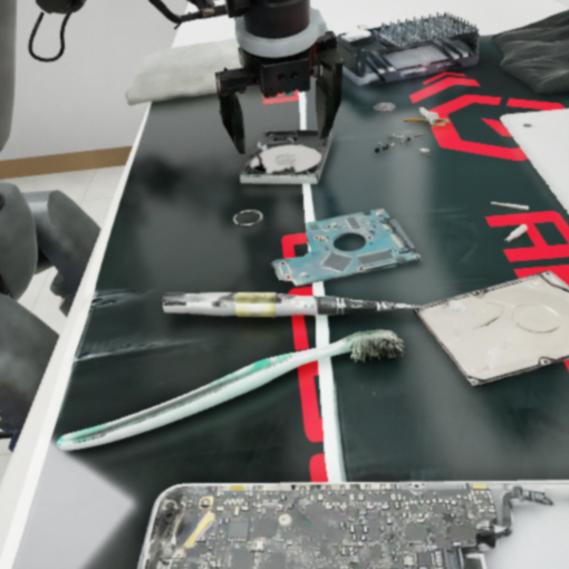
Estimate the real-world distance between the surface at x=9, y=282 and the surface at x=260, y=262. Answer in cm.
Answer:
32.7 centimetres
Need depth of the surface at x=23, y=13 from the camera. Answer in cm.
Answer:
210.2 centimetres
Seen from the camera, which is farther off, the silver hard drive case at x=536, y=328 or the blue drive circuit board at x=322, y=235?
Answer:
the blue drive circuit board
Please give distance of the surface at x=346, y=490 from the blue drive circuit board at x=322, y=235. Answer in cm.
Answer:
22.8 centimetres
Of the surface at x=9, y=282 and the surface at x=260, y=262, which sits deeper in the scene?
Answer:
the surface at x=9, y=282
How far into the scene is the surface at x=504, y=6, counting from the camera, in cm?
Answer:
91.9 centimetres
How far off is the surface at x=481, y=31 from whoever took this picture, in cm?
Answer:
82.5 centimetres
